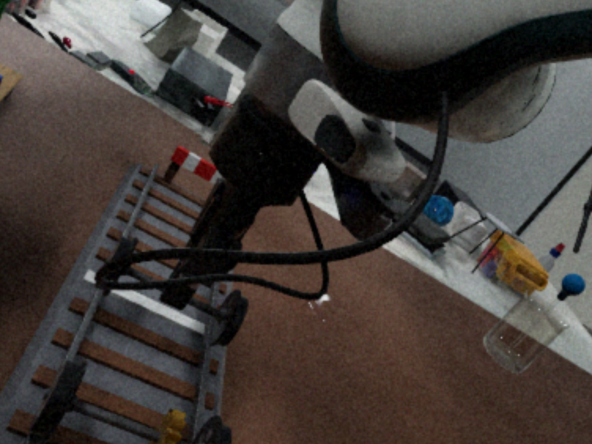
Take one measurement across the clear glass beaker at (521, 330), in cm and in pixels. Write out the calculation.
Actual size: about 8.7 cm
Endpoints: (505, 314), (543, 352)
Size in the image = sqrt((543 - 505)^2 + (352 - 314)^2) = 54 px
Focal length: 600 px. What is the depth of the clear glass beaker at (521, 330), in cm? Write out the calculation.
Depth = focal length * actual size / size in the image = 600 * 8.7 / 54 = 96.7 cm
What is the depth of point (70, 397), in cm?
34.8
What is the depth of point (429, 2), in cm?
25.3
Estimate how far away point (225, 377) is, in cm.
56.0
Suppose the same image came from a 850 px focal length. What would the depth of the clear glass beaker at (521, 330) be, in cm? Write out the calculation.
Depth = focal length * actual size / size in the image = 850 * 8.7 / 54 = 136.9 cm
